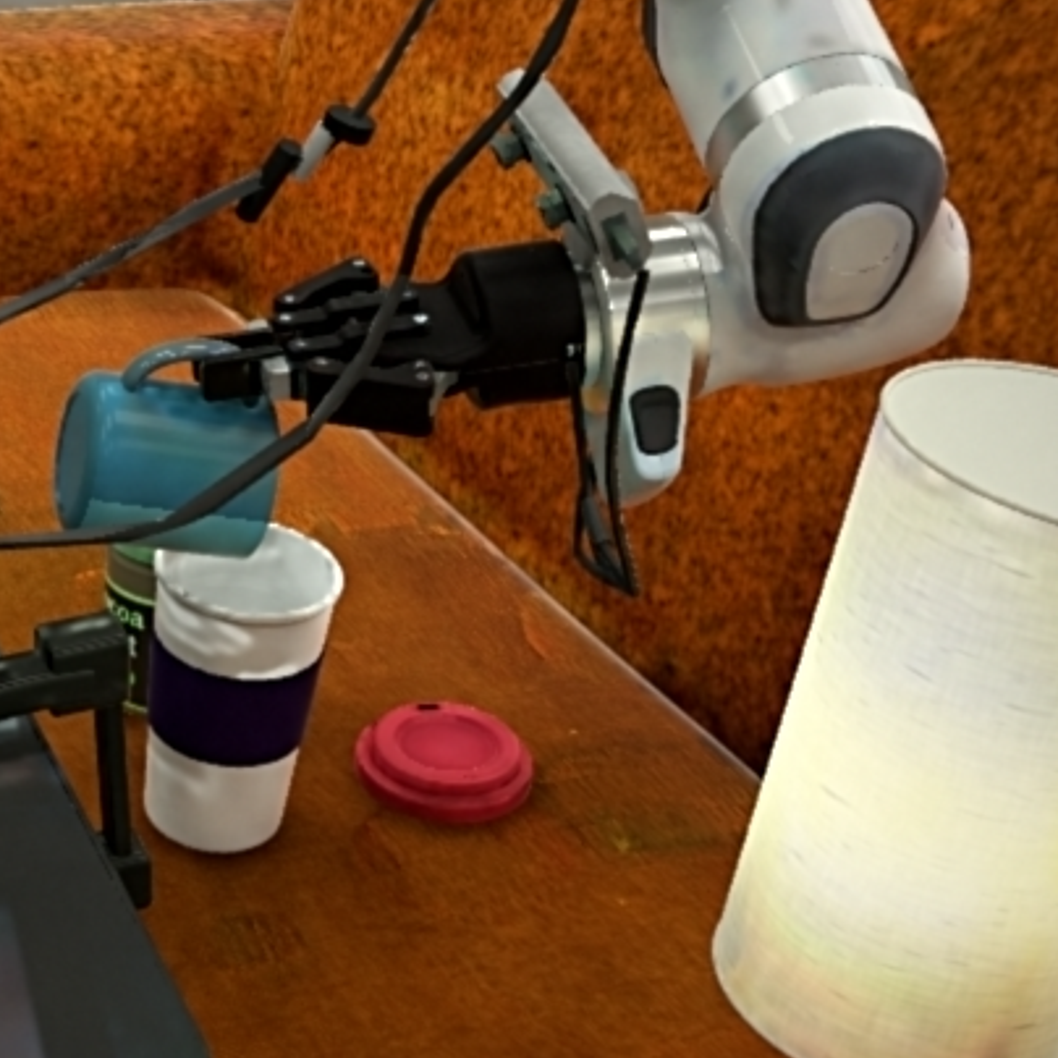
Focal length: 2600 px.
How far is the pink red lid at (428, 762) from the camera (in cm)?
139.5
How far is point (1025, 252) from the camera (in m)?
1.333
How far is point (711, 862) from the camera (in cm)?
134.7
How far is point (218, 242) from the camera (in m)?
1.971
